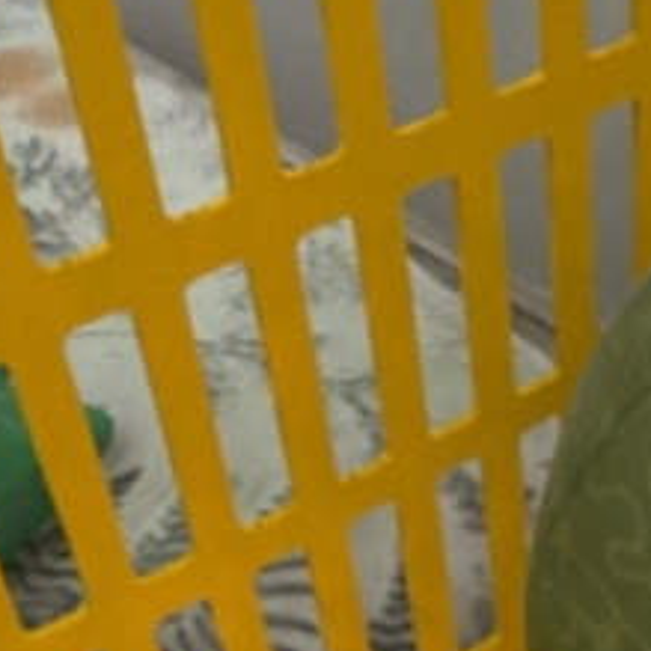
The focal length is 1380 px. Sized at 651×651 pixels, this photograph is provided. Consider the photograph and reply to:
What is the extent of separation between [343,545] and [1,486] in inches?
3.59

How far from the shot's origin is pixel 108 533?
6.86 inches

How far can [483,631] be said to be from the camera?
0.830 feet

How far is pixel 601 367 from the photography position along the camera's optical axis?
16.5cm

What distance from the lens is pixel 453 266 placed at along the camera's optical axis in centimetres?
37.7

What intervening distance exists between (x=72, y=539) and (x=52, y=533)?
0.389 feet

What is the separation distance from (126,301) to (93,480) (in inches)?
0.92

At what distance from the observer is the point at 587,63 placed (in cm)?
18.8

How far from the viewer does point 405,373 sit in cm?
19.1

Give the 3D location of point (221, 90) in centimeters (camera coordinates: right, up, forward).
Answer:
(-1.2, 2.7, 15.9)

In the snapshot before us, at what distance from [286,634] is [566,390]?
0.08 meters

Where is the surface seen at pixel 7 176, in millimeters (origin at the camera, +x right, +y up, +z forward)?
(-34, 16, 149)

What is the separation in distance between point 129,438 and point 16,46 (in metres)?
0.23

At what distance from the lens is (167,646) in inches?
10.15

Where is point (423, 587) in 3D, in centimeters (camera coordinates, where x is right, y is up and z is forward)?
(1.5, -4.0, 21.0)

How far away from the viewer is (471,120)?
0.18m

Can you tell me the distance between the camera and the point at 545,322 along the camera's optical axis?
1.154 feet
